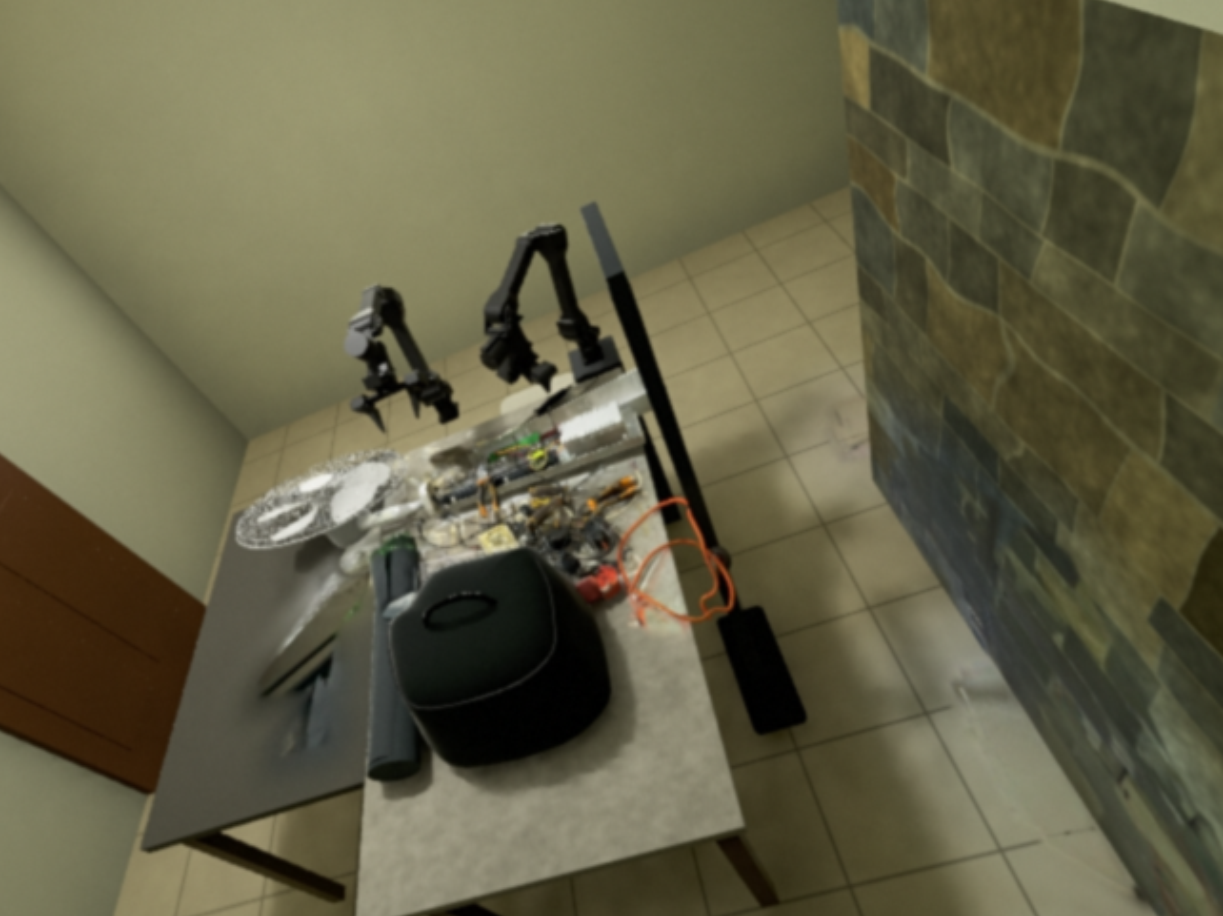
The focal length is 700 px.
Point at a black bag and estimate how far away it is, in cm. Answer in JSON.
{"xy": [484, 696], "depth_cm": 117.8}
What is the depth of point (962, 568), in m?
1.732
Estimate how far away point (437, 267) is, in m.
3.394
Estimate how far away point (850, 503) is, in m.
2.227
